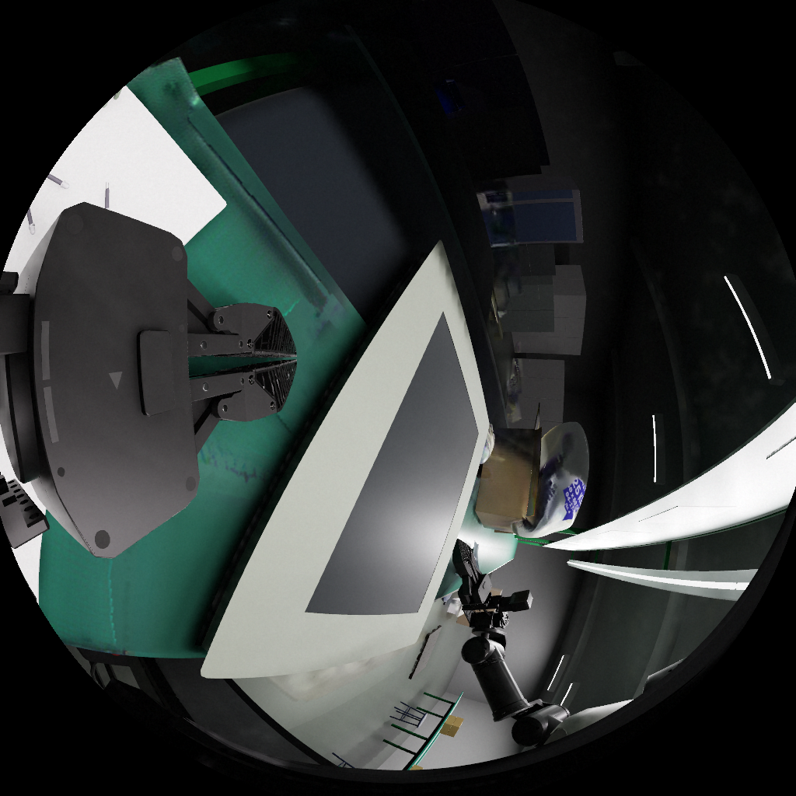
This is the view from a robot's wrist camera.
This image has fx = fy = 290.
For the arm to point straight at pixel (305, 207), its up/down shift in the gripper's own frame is 5.7 in up.
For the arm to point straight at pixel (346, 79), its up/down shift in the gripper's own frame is 17.2 in up.
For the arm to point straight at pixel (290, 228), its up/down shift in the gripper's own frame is 4.2 in up.
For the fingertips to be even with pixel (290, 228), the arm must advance 0.5 in.
